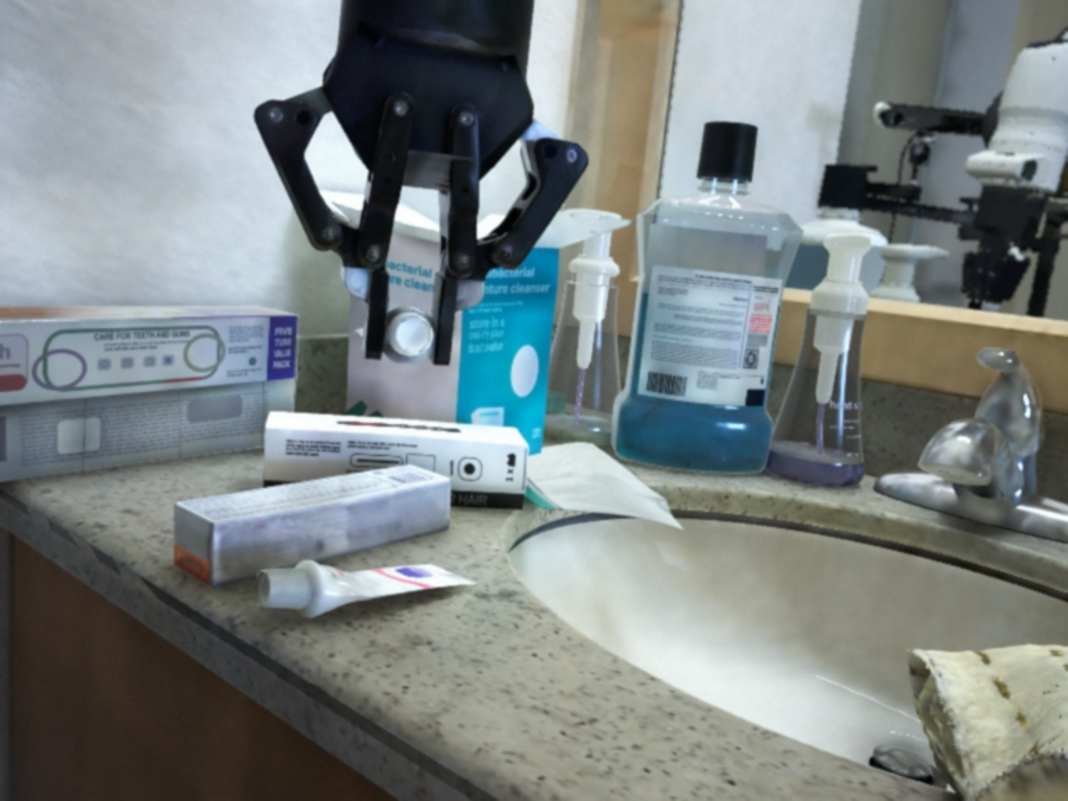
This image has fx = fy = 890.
* **depth reading for the small white tube @ (303, 581):** 14.2 in
* **more distant of the long box @ (387, 497) / the clear pump bottle @ (825, 395):** the clear pump bottle
* **the blue mouthwash bottle @ (700, 281) width across:** 4.4 in
* **the blue mouthwash bottle @ (700, 281) length estimate:** 8.8 in
